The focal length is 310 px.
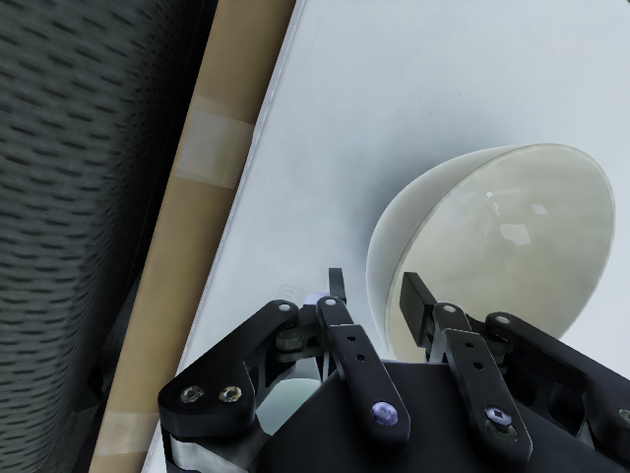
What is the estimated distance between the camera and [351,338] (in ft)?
0.316

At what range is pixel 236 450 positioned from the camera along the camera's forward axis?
7.3cm

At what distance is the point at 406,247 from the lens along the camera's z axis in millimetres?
136

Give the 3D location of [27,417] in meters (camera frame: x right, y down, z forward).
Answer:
(-0.236, 0.148, 0.252)

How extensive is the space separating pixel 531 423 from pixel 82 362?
1.271 feet

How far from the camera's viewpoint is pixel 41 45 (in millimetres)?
171

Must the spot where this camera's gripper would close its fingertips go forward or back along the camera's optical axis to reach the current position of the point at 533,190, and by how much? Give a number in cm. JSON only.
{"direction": "forward", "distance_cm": 2.6}

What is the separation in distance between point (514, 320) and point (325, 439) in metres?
0.089

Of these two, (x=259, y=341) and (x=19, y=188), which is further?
(x=19, y=188)

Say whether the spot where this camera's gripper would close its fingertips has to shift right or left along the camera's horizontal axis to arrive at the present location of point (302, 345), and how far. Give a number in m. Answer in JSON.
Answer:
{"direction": "left", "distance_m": 0.036}

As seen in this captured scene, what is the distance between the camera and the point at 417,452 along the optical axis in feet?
0.220

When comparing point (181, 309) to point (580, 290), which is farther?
point (181, 309)

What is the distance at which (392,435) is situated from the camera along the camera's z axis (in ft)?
0.211

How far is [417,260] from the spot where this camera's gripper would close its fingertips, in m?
0.076

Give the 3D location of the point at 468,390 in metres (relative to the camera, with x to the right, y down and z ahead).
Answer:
(0.038, 0.038, 0.076)

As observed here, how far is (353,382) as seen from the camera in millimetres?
77

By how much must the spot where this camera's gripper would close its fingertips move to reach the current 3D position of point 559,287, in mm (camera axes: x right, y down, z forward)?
(133, 7, 35)

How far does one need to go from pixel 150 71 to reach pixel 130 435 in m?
0.293

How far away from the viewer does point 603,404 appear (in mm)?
80

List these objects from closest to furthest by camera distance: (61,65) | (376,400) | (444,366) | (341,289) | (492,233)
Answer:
(376,400) → (444,366) → (341,289) → (61,65) → (492,233)

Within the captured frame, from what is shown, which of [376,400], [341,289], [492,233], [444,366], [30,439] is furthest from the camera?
[30,439]

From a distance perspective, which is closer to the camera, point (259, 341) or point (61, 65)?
point (259, 341)

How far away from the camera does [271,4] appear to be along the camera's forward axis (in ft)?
0.608

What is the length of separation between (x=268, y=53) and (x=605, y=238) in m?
0.231

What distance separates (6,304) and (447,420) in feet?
0.920

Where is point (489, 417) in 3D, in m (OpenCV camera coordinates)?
(0.039, 0.041, 0.069)

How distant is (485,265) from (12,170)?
32.6 centimetres
